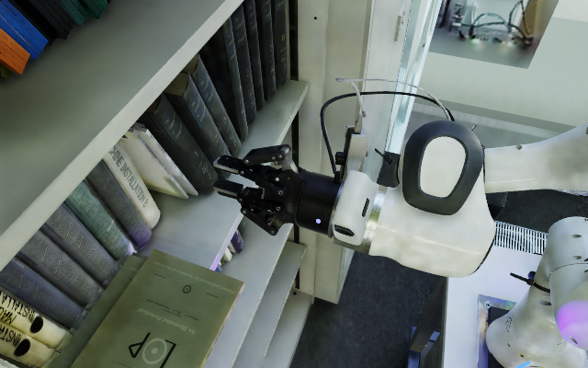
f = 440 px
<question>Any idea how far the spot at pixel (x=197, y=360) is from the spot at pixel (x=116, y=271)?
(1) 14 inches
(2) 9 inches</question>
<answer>(2)</answer>
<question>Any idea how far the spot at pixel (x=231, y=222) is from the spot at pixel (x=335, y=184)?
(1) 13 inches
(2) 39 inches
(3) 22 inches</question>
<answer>(1)</answer>
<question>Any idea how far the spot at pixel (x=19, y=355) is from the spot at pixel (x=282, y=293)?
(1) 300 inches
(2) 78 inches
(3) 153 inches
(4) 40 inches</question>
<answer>(4)</answer>
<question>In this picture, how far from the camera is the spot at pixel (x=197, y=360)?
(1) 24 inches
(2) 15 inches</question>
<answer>(1)</answer>
